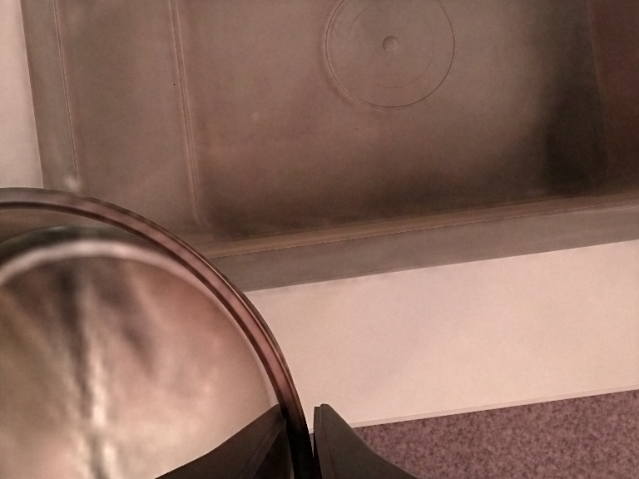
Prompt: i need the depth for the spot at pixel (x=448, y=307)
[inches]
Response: 6.9 in

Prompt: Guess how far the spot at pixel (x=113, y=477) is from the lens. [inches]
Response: 4.5 in

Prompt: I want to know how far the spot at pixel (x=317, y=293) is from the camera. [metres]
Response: 0.175 m

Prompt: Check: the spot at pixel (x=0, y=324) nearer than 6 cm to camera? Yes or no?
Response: no

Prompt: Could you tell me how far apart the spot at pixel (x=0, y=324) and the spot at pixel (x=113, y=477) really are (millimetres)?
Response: 41 mm

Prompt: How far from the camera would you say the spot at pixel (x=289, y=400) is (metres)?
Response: 0.083 m

